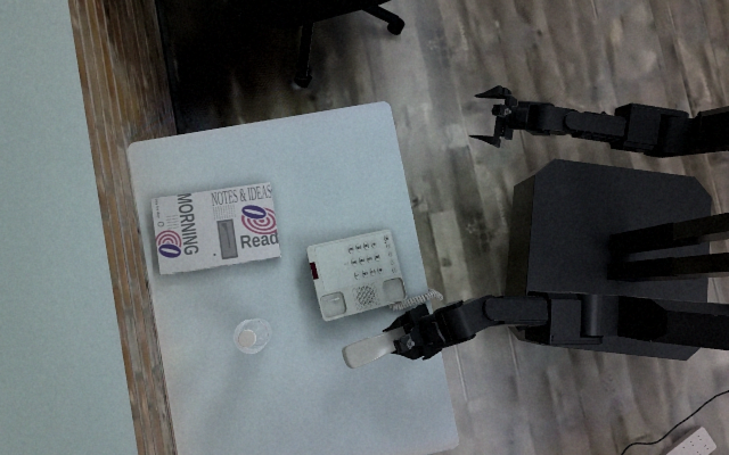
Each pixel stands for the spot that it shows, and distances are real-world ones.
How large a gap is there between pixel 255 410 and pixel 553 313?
665mm

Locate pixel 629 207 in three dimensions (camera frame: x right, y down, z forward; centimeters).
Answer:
(86.7, -6.5, 198.3)

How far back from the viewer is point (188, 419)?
4.295ft

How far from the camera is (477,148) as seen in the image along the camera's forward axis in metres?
2.22

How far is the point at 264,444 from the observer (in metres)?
1.32

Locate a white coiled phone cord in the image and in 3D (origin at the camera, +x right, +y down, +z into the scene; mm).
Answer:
(410, 302), at (104, 169, 1369)

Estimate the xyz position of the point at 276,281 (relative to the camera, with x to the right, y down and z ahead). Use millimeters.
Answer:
(-198, 121, 1357)

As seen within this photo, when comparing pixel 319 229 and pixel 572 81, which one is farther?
pixel 572 81

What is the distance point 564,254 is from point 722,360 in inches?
32.41

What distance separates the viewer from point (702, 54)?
2348mm

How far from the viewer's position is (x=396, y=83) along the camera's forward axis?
222.4 cm

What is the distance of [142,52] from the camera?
1.73m

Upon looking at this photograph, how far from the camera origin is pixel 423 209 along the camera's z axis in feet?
7.15

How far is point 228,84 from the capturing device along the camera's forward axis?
2.17 metres

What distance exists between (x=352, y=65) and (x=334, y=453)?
140.7 centimetres

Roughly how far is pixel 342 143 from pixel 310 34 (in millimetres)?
858

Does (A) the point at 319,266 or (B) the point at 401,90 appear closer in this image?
(A) the point at 319,266

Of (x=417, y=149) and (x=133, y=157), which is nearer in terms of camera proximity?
(x=133, y=157)
